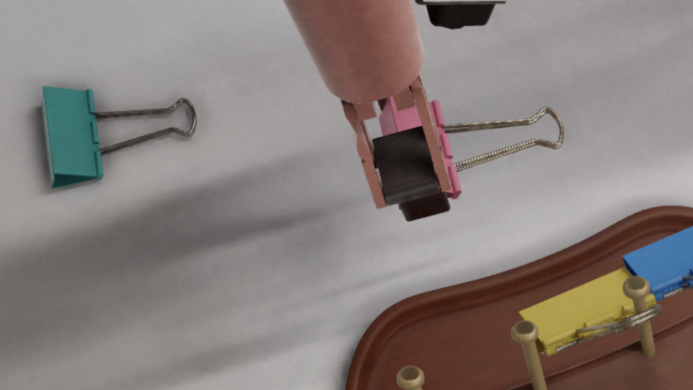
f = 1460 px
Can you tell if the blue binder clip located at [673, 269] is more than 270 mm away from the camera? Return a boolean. True
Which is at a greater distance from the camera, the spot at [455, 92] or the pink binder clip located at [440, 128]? spot at [455, 92]
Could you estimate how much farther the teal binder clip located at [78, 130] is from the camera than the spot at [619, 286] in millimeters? 169
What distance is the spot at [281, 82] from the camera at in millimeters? 796
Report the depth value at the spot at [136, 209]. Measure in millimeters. 776
